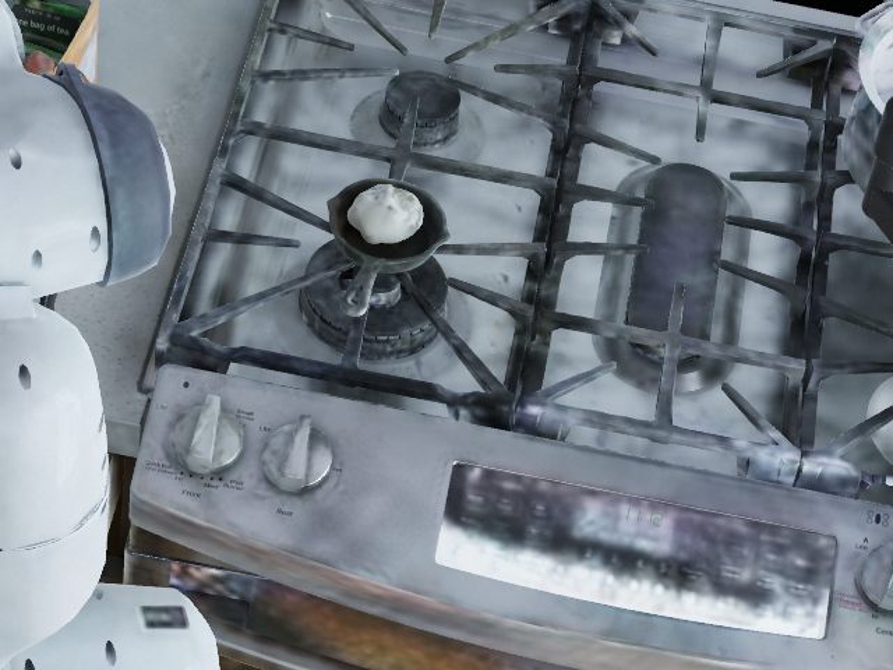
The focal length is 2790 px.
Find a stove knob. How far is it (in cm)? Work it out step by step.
Location: (310, 450)
Edges: (266, 476), (327, 438)
Size in pixels = sqrt((327 - 266)^2 + (476 - 438)^2) = 72 px
Actual size: about 5.3 cm
Depth = focal length * actual size / size in pixels = 2790 * 5.3 / 72 = 205.4 cm
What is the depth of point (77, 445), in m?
1.46
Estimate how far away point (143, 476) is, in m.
2.07
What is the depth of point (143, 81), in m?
2.38
